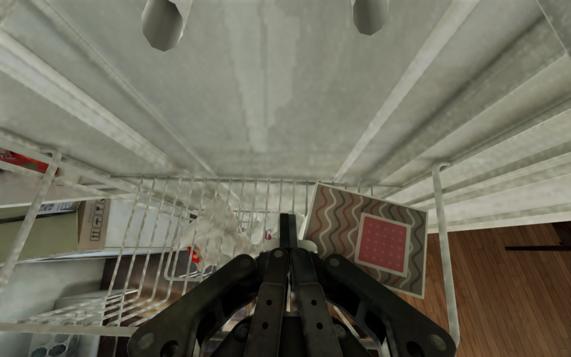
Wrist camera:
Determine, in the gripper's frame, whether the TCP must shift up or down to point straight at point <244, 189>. down
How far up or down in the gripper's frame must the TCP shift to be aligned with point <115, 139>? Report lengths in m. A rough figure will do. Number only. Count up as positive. 0.06
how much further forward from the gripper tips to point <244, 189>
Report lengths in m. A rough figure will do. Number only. 0.11
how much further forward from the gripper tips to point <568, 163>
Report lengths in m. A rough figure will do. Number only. 0.03
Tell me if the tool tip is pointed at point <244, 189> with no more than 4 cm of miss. no
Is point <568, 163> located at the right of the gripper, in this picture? yes
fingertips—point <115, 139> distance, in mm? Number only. 141
